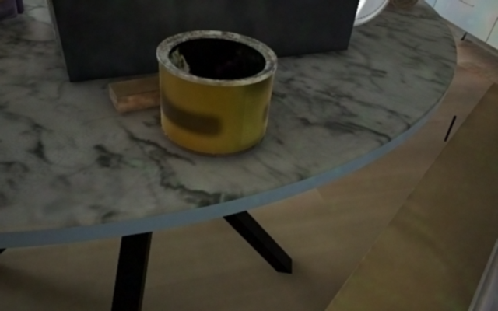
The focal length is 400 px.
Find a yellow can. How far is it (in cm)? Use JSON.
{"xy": [226, 113], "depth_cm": 26.9}
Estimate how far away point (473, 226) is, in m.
0.30
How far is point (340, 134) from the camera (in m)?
0.33
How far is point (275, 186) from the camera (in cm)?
27.7
